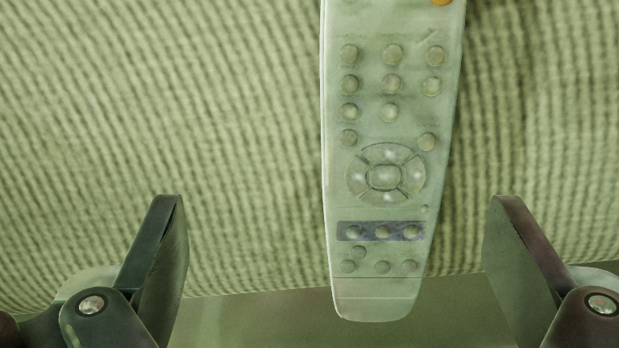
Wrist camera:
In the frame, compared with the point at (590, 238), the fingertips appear higher.
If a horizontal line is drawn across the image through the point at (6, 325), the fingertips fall above it.
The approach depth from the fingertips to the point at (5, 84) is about 0.077 m.
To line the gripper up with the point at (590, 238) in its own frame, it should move 0.119 m to the right and 0.066 m down.
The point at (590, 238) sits 0.155 m from the gripper's fingertips.
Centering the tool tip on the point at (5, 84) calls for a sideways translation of 0.126 m to the left.
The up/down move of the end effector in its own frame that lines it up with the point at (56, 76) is 0.009 m up.
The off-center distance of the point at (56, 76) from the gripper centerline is 0.105 m to the left.
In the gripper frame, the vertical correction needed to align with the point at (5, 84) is 0.006 m up.
